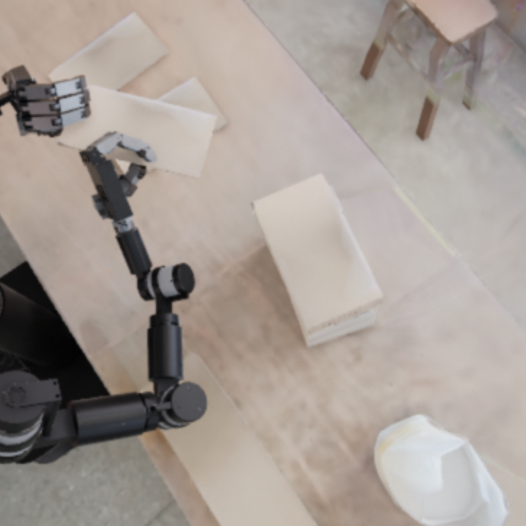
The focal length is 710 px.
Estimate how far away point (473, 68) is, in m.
2.510
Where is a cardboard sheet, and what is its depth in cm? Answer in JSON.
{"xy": [122, 41], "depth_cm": 204.8}
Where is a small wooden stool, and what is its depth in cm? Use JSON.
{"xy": [457, 7], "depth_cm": 224.8}
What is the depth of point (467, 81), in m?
2.621
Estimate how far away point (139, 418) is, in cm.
130.2
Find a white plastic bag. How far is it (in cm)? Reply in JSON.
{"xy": [416, 461], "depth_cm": 145.1}
